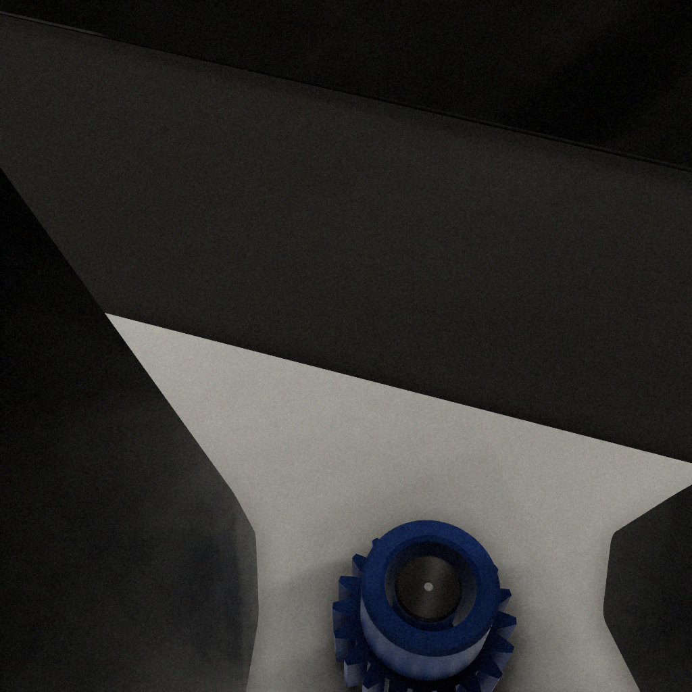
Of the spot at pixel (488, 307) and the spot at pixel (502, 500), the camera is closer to the spot at pixel (502, 500).
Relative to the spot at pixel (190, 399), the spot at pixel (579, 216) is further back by 35 millimetres.
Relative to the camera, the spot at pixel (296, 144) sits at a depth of 175 millimetres.
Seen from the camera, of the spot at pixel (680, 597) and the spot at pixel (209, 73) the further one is the spot at pixel (209, 73).
